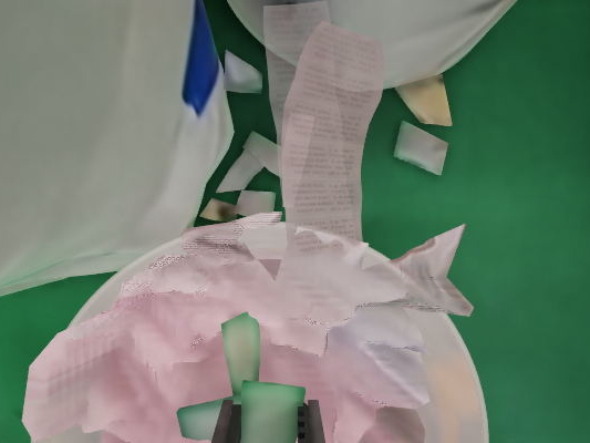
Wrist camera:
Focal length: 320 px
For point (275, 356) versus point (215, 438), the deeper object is point (275, 356).
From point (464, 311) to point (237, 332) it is 0.092 meters.
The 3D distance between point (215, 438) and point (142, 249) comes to 0.136 meters.
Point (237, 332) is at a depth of 0.143 meters.
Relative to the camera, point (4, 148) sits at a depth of 0.056 meters.
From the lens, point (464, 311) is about 0.110 meters away.
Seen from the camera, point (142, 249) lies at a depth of 0.202 meters.
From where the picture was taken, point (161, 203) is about 0.175 meters away.
